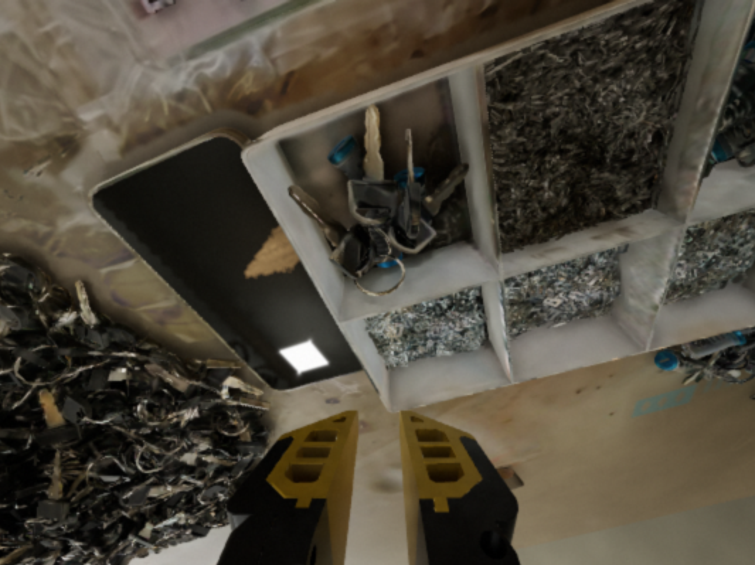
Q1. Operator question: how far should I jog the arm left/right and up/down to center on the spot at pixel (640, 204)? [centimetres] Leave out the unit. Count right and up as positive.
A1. (12.8, 9.4)

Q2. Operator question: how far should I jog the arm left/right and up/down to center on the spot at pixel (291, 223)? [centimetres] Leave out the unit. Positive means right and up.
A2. (-3.7, 8.9)

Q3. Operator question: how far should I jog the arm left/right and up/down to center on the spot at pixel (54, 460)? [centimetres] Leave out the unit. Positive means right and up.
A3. (-24.0, -9.1)

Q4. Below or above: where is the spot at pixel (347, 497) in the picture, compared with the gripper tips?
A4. below

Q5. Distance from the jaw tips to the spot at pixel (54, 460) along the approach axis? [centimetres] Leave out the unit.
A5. 5.5

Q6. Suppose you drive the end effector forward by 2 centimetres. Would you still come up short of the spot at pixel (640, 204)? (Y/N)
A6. Y

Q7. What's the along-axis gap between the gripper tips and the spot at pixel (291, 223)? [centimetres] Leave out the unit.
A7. 1.8

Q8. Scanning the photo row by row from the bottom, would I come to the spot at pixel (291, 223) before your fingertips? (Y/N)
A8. N

